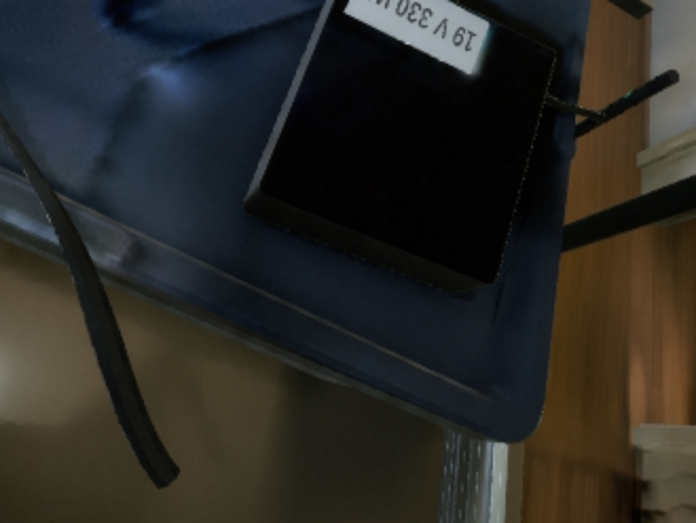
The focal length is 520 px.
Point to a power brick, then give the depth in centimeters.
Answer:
(400, 145), 24.5 centimeters

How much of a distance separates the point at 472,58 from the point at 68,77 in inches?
7.51

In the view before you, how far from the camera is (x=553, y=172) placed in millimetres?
333

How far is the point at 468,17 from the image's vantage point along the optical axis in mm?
274

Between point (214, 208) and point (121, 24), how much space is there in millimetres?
97

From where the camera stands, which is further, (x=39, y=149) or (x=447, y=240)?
(x=447, y=240)

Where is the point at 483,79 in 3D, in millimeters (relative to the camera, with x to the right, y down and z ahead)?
(66, -90, 274)

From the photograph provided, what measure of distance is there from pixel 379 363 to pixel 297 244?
0.069 m

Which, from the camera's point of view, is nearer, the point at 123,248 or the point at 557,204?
the point at 123,248

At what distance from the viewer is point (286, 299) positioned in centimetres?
24.2

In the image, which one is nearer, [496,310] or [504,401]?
[504,401]

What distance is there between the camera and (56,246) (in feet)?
0.642

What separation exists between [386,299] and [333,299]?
0.100 feet

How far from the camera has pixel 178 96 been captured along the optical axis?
242mm

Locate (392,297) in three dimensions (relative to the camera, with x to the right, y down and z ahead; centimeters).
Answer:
(2.2, 1.9, 27.3)

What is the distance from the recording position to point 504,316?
0.991 feet

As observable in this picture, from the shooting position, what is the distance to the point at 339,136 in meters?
0.231

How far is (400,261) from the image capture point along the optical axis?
0.255m
